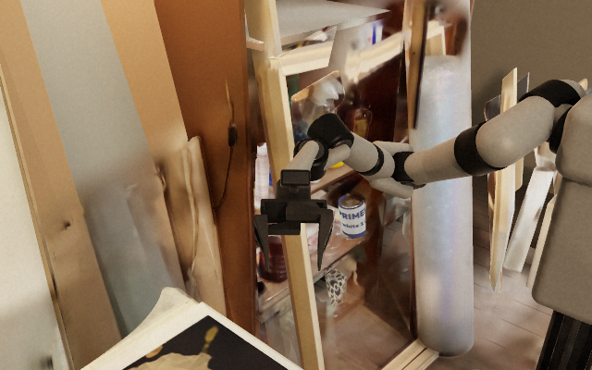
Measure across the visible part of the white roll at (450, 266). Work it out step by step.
True size ≈ 18.4 cm
Edge pixels: (414, 266), (472, 266)
Size in the image = 472 - 414 = 58 px
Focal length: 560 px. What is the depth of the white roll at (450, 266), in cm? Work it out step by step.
Distance = focal length × true size / size in the image = 560 × 18.4 / 58 = 177.7 cm
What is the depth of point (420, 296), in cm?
188.6
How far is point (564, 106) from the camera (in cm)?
96.4
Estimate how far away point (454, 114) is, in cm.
166.1
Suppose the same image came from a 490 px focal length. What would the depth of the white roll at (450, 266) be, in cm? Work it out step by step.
Distance = focal length × true size / size in the image = 490 × 18.4 / 58 = 155.4 cm
